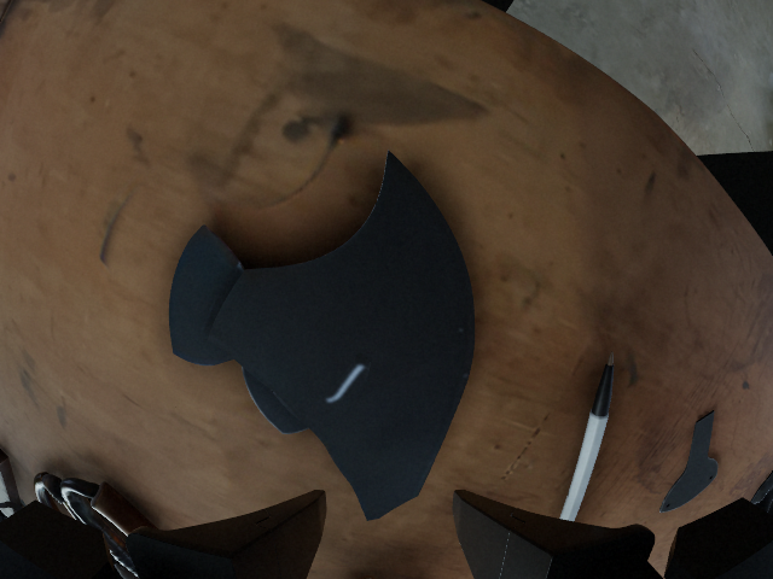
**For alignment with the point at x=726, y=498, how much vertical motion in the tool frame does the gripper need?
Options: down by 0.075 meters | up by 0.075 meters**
down by 0.075 meters

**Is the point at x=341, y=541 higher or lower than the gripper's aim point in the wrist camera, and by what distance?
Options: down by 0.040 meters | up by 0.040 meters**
down by 0.040 meters

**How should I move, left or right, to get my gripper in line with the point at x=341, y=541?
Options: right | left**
left

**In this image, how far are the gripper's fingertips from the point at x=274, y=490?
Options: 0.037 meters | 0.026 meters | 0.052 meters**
0.052 meters

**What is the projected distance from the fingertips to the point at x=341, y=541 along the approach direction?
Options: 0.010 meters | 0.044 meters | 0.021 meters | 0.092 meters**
0.021 meters

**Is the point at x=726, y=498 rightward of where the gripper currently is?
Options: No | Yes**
Yes

